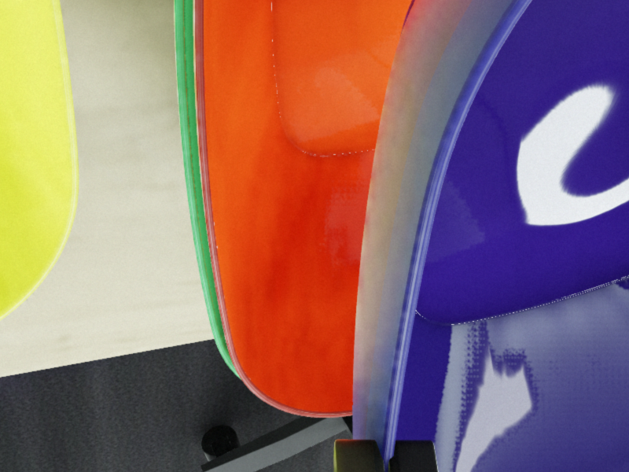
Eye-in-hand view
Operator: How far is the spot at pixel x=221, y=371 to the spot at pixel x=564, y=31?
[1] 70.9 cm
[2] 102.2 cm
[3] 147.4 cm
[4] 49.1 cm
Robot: [3] 147.4 cm
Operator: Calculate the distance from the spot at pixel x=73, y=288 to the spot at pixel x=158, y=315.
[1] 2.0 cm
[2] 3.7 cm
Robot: [2] 3.7 cm
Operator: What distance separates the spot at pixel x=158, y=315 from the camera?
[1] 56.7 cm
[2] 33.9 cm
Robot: [2] 33.9 cm
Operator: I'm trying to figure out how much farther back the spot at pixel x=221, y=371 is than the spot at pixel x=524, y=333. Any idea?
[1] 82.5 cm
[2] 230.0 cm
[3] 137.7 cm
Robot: [3] 137.7 cm
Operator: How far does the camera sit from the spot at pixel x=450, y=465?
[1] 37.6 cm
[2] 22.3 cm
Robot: [2] 22.3 cm
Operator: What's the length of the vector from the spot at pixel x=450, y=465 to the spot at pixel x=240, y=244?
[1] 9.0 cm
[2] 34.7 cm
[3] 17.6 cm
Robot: [1] 9.0 cm
